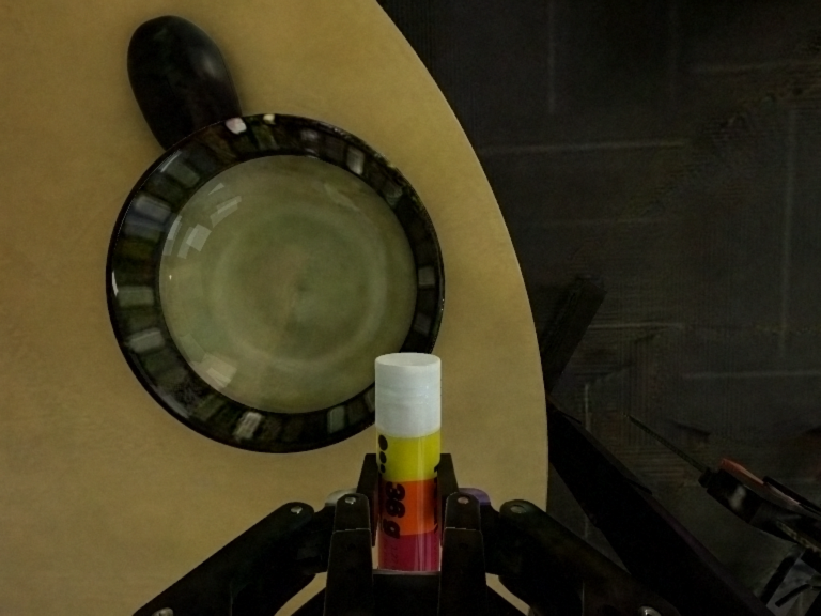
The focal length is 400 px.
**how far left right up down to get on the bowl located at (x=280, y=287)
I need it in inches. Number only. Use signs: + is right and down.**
[-3.6, -3.3]

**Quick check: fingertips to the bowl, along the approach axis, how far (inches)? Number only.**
4.2

